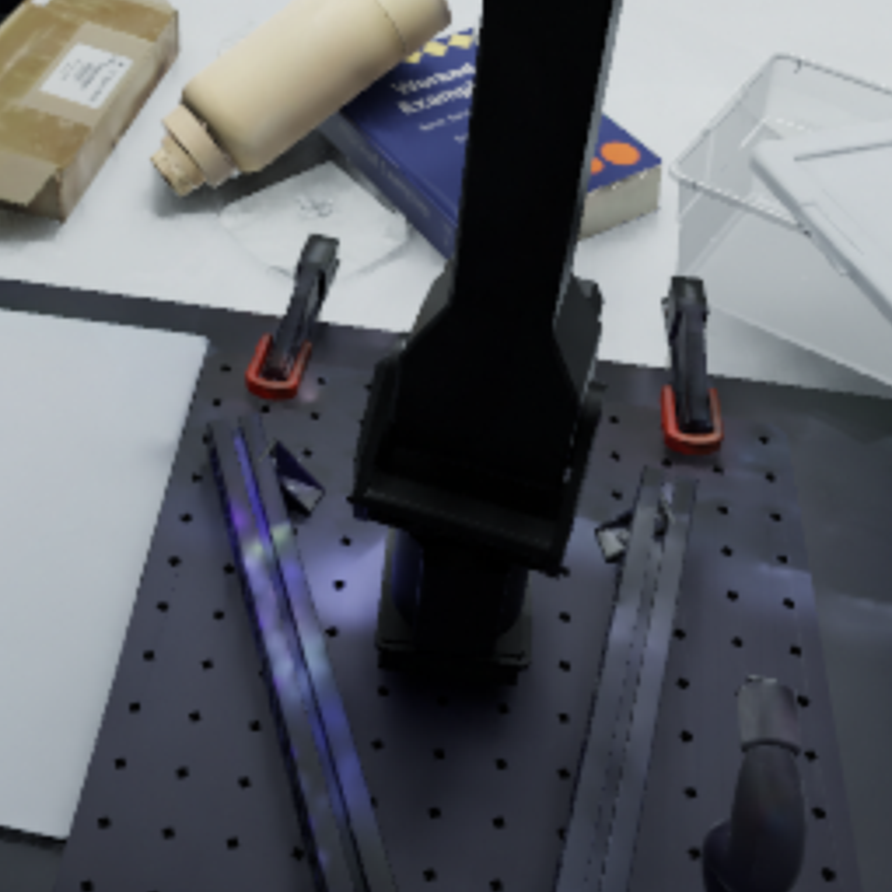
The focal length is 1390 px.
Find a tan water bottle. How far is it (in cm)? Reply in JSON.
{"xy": [341, 40], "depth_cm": 105.9}
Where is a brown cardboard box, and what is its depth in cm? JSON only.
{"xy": [43, 155], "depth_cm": 105.1}
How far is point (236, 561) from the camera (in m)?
0.629
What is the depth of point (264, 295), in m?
1.012
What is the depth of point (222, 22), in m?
1.304
